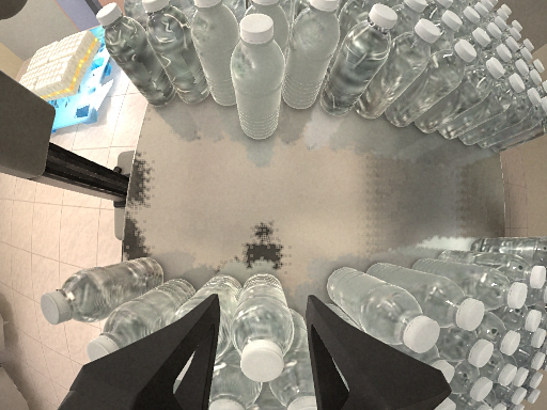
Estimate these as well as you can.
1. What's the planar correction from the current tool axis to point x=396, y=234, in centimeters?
right: 21.5cm, down: 7.9cm
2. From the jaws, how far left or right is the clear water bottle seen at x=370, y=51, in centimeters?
right: 11.5cm
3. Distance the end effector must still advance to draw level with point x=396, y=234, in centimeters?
22.8cm
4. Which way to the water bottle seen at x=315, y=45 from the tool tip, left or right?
right
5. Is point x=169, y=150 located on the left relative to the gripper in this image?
yes
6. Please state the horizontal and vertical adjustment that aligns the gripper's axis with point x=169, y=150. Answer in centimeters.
left: 15.8cm, up: 5.3cm
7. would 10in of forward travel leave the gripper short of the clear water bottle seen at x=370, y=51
no
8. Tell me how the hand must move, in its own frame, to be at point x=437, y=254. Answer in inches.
right: 12.1in, down: 4.6in, forward: 8.4in
